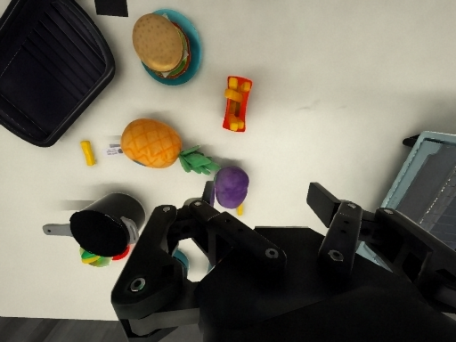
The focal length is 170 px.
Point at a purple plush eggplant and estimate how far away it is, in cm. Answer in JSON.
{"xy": [232, 195], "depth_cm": 32.2}
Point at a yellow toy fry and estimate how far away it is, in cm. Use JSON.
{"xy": [87, 144], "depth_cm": 34.5}
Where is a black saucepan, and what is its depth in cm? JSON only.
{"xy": [94, 224], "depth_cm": 38.6}
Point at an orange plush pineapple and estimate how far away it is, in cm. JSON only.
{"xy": [158, 137], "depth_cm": 27.7}
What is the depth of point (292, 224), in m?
0.423
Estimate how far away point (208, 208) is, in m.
0.106
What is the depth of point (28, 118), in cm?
33.4
